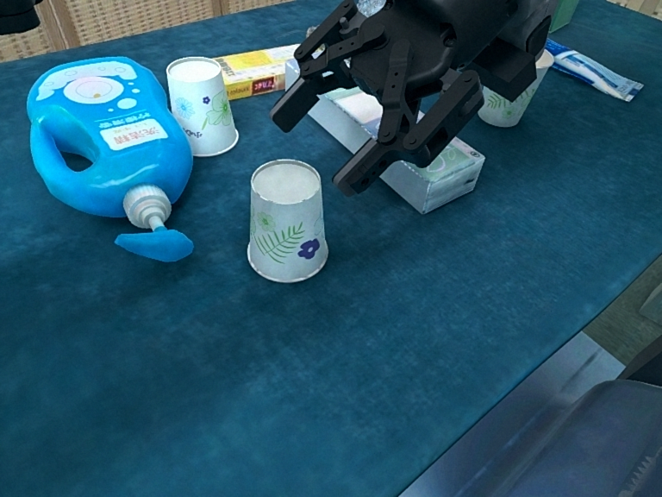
<question>Find the real distance, not the image one, between the blue detergent bottle at column 140, row 128 and point column 219, row 382. Report lengths in millimeters.</question>
<answer>244 mm.</answer>
<question>From the camera, how far is the blue detergent bottle at column 140, row 128 (millimeters)?</question>
<answer>399 mm.</answer>
<question>i need the depth for the white paper cup at column 273, row 235
Report lengths in millimeters.</question>
<answer>334 mm.</answer>
<question>What's the depth of point column 585, row 45 in this frame (millimeters)?</question>
<answer>735 mm.</answer>
<question>Point column 154, row 322 is how far from the camera (millimeters)?</question>
<answer>335 mm.</answer>
<question>Distance from the white paper cup at column 273, row 235 to point column 533, row 163 (millimeters)?</question>
<answer>337 mm.</answer>
<question>does the camera sit more than 200 mm from point column 379, row 332
Yes or no?</question>
<answer>Yes.</answer>
